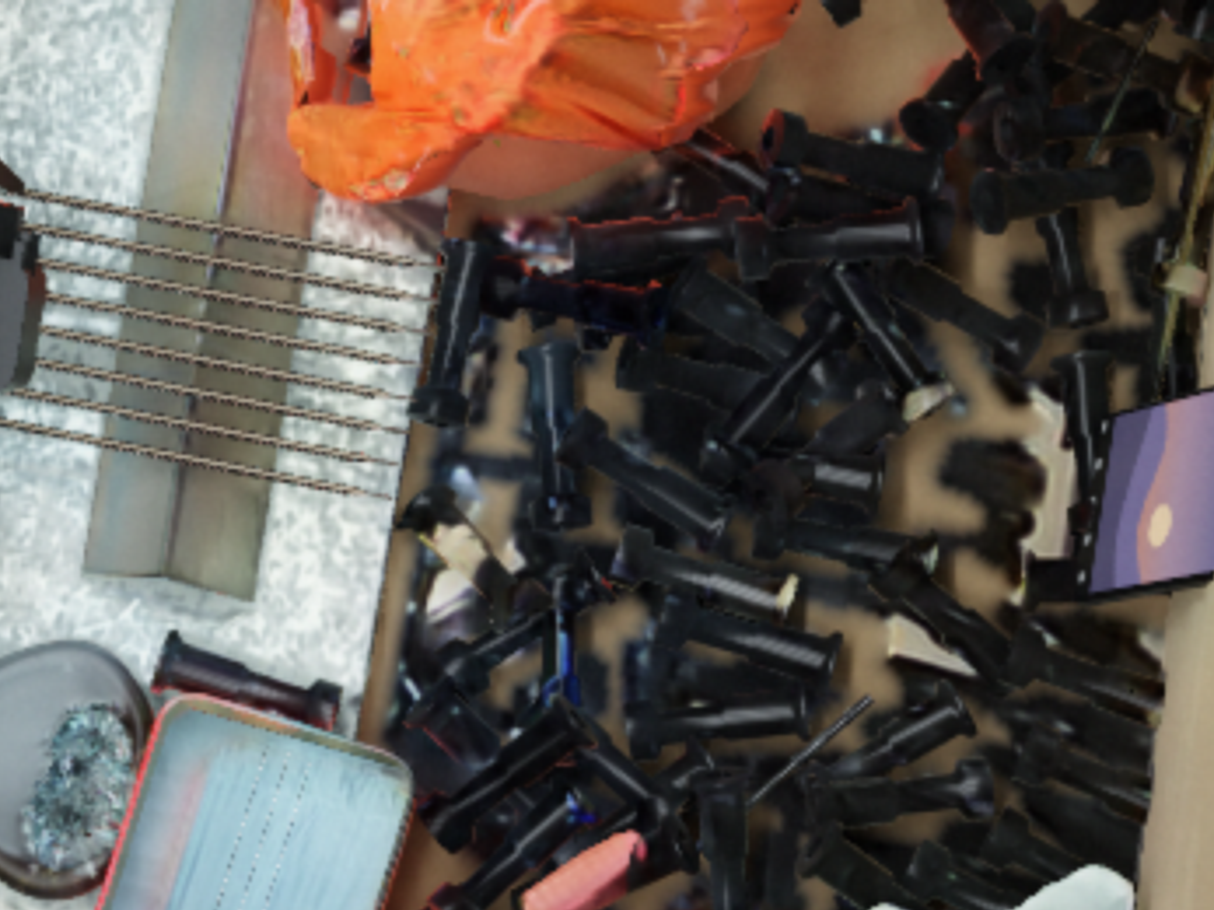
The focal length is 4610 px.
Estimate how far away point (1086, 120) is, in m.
1.835
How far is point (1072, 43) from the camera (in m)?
1.810
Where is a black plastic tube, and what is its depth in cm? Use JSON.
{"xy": [841, 334], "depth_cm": 180.0}
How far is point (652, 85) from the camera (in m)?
1.772
